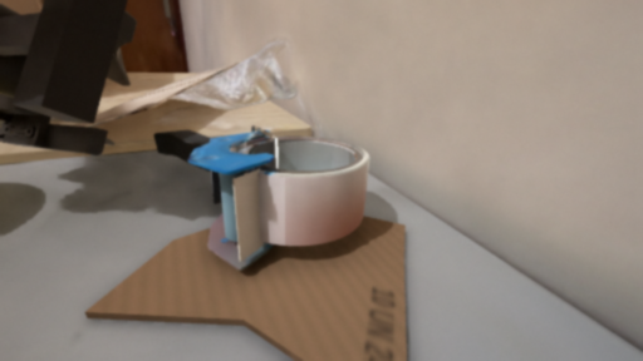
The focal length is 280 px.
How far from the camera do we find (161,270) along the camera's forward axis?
0.533 ft

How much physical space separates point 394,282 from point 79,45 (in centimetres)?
22.4

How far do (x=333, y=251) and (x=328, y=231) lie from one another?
0.027 m

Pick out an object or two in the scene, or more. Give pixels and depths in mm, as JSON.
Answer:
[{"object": "clear bubble wrap sheet", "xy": [243, 82], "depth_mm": 470}, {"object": "blue tape dispenser", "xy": [288, 196], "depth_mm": 152}]

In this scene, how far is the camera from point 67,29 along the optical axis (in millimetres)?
146

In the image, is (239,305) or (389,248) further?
(389,248)

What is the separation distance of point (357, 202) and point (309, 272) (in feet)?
0.172

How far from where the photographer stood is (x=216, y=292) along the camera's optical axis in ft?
0.494

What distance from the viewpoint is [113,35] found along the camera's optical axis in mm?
168

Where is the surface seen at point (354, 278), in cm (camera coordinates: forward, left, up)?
(16.5, -2.0, -5.9)

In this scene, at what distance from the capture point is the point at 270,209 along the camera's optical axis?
15.7cm

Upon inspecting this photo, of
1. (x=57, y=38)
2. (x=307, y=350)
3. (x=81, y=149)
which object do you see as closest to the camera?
(x=307, y=350)

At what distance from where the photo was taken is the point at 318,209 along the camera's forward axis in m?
0.158

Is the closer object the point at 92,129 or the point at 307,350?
the point at 307,350

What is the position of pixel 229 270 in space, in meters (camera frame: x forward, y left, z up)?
(0.166, 0.056, -0.054)

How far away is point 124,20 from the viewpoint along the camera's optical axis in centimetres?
21.9

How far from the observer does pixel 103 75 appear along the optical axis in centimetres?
16.5
